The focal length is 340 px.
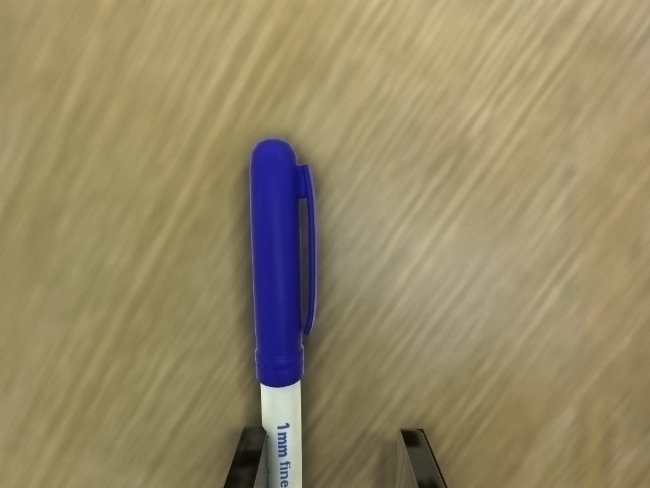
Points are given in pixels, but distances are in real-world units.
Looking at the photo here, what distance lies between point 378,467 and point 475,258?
71 mm

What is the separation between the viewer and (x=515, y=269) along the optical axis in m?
0.098

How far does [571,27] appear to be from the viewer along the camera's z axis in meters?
0.089

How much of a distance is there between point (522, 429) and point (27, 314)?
151mm

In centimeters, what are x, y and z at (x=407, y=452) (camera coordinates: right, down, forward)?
(2.0, 5.1, 8.3)

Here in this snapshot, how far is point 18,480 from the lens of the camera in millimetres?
105

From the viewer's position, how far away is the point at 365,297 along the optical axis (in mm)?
98

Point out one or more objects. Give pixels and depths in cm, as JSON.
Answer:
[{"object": "marker", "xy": [289, 472], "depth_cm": 9.3}]

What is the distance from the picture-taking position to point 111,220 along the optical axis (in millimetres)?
94

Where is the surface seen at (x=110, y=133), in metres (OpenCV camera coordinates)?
(-0.057, -0.029, 0.090)

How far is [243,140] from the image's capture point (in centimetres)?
9.1

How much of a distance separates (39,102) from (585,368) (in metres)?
0.171

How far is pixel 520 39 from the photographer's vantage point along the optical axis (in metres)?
0.089

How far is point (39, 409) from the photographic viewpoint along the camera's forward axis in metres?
0.102

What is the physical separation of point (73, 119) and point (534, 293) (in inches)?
5.35
